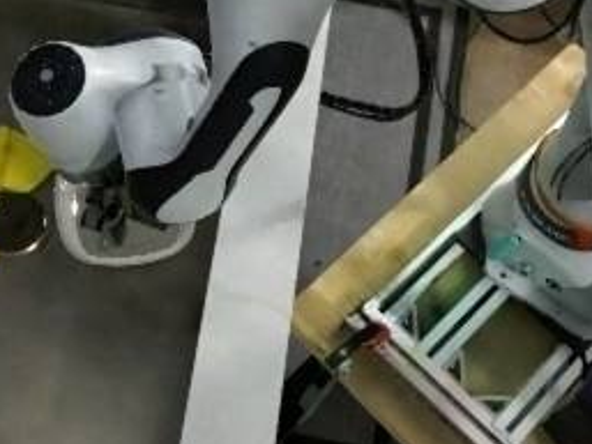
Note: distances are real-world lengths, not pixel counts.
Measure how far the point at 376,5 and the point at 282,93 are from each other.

roughly 155 cm

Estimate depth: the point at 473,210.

roughly 113 cm

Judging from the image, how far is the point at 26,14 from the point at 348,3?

roughly 108 cm

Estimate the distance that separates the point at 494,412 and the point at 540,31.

roughly 142 cm

